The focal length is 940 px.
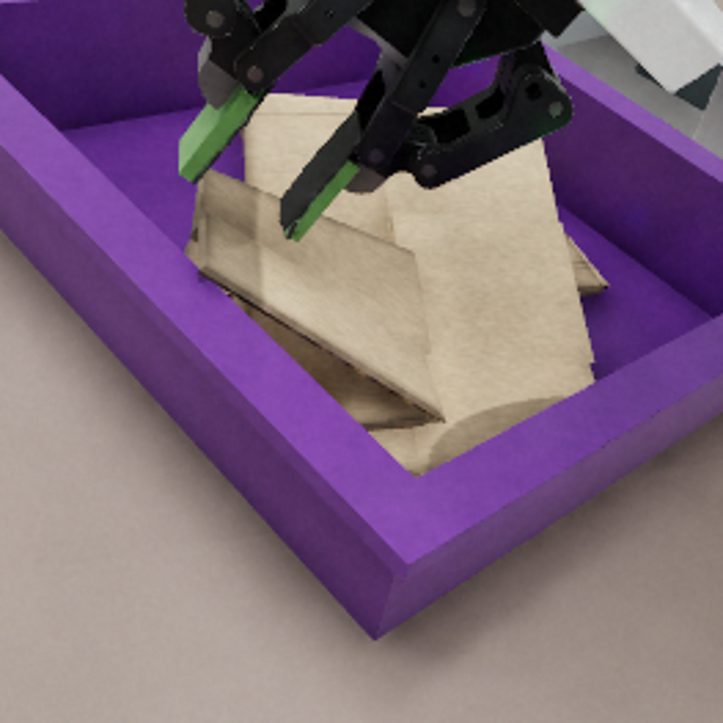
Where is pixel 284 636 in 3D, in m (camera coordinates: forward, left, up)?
(0.302, 0.024, -0.088)

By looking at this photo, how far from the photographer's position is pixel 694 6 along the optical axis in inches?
7.74

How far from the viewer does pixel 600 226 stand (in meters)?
0.512

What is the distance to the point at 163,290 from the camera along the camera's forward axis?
314 mm

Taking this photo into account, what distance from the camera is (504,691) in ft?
0.970

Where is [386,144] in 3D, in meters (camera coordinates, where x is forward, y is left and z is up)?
(0.319, -0.009, 0.071)

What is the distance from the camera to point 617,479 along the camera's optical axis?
14.73 inches

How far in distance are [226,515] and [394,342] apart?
9.3 cm

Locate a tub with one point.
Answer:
[103,72]

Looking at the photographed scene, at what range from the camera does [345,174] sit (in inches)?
12.88

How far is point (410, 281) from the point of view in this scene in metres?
0.405

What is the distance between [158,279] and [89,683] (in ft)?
0.414

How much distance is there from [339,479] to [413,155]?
0.122 metres

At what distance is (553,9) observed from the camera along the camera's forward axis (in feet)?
0.834
